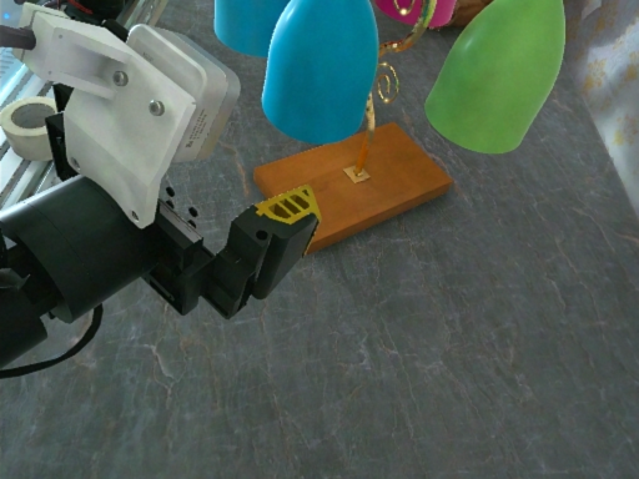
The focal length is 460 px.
The segment joining the spot at pixel (x=436, y=241) and the green wine glass near (x=488, y=114) has a length of 0.223 m.
In camera coordinates, the green wine glass near (x=488, y=114) has a depth of 0.323 m.
In this image, the depth of the blue wine glass near (x=311, y=94) is roughly 0.309 m.
Of the two, the spot at pixel (x=436, y=241) and the spot at pixel (x=473, y=422), the farther is the spot at pixel (x=436, y=241).
A string stretched from the spot at pixel (x=182, y=258) to the blue wine glass near (x=311, y=94) would measure 0.158 m.
In this image, the depth of the spot at pixel (x=191, y=349) is roughly 0.406 m.
The distance between the camera and the spot at pixel (x=182, y=258) comes out to 0.207 m.
The camera depth at the spot at pixel (x=409, y=261) is 0.503 m.
